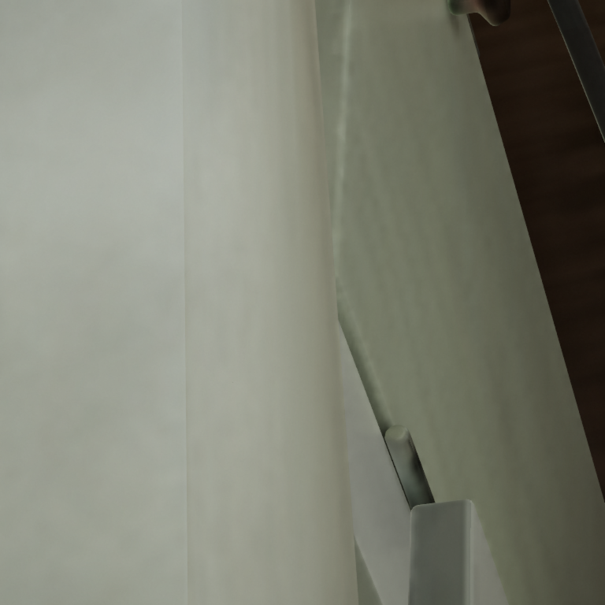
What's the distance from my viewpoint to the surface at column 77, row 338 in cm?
40.5 cm
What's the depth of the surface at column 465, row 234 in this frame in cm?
98.9 cm
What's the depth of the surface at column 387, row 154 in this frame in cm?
84.1 cm
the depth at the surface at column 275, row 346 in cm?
40.0 cm
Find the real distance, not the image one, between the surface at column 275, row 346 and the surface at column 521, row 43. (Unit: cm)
145.7 cm
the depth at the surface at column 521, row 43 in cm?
183.3 cm
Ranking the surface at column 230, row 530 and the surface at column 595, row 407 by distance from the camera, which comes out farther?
the surface at column 595, row 407
